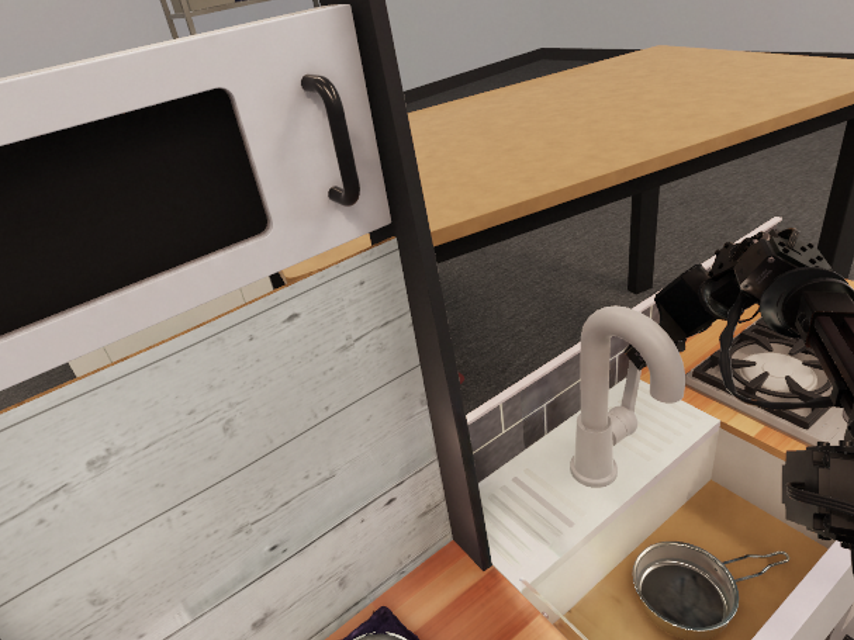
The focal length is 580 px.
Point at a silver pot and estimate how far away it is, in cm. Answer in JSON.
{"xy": [702, 604], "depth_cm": 58.7}
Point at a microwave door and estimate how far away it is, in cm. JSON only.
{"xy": [35, 238], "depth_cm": 28.4}
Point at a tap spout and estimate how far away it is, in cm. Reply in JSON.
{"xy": [591, 412], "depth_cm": 57.0}
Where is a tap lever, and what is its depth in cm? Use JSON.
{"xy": [631, 391], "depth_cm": 60.8}
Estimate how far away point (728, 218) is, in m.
2.16
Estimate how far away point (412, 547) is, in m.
0.55
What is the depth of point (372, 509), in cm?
49.5
